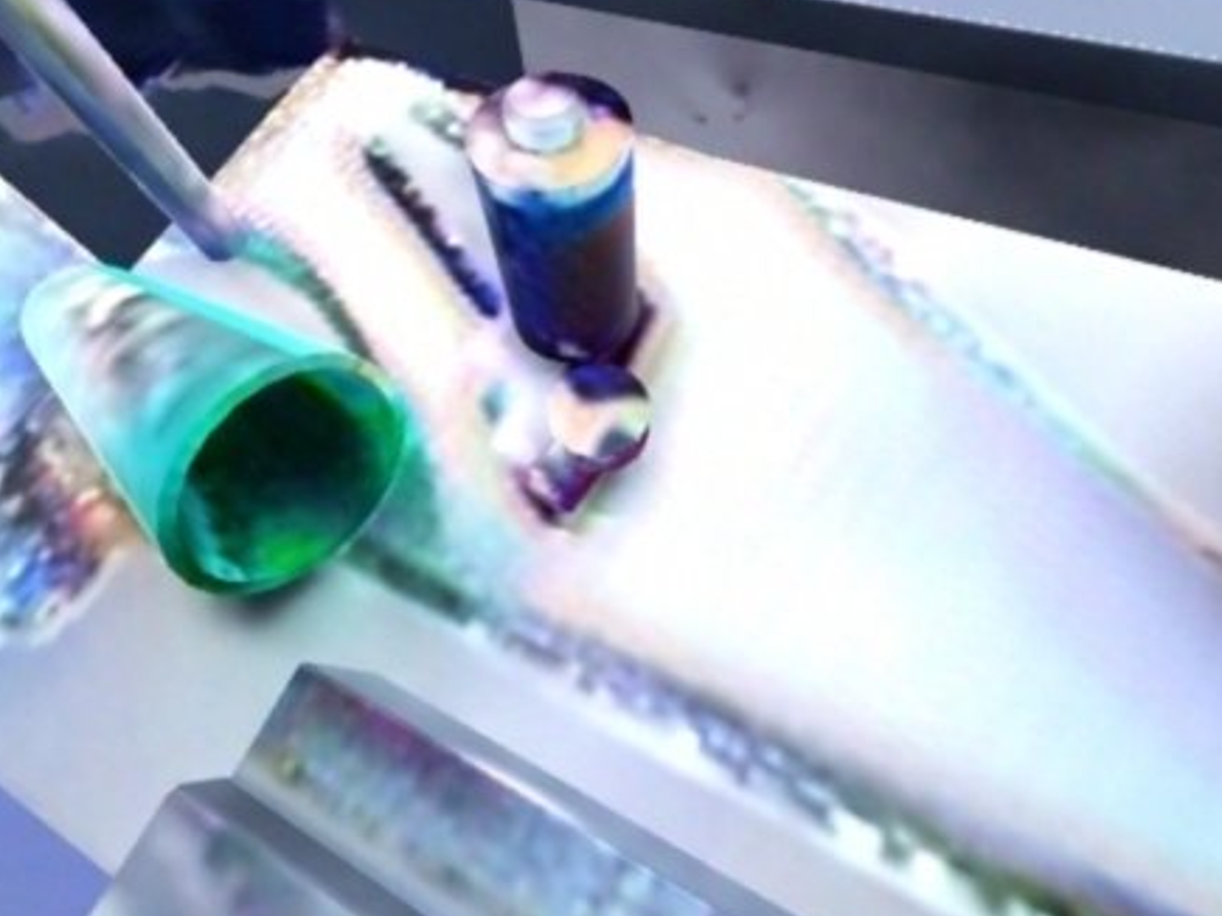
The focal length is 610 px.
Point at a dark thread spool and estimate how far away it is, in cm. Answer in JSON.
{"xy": [563, 200], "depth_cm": 10.6}
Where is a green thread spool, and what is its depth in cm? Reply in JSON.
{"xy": [192, 377], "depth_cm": 10.3}
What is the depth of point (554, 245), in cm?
11.6
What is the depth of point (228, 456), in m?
0.143
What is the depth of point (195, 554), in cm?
11.1
